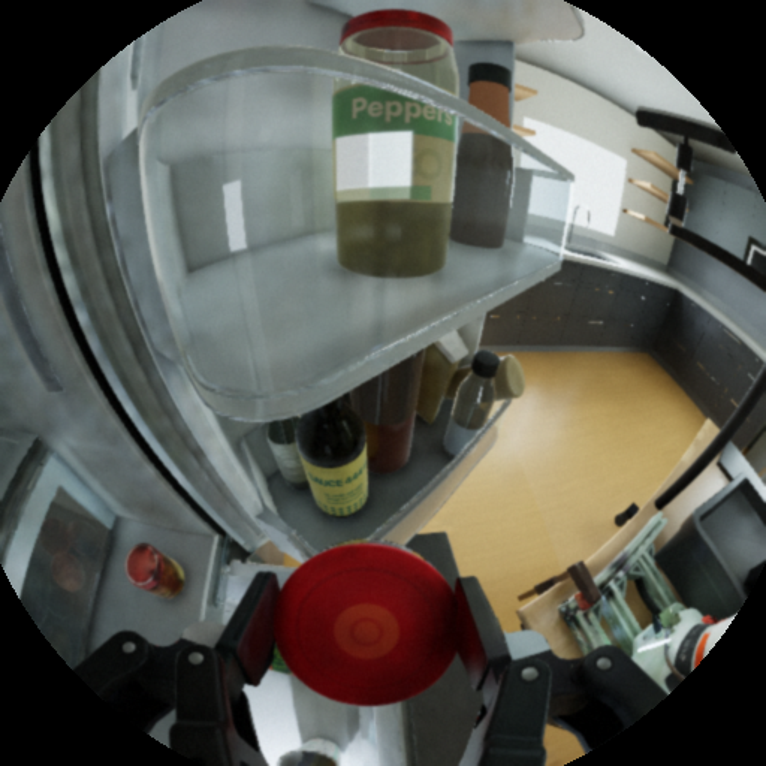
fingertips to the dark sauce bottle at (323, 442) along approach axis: 14 cm.
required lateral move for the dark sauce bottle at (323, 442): Left.
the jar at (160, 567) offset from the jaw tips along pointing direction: 12 cm.
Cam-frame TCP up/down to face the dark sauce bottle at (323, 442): Up.
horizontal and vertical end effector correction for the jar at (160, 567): 25 cm left / 16 cm down.
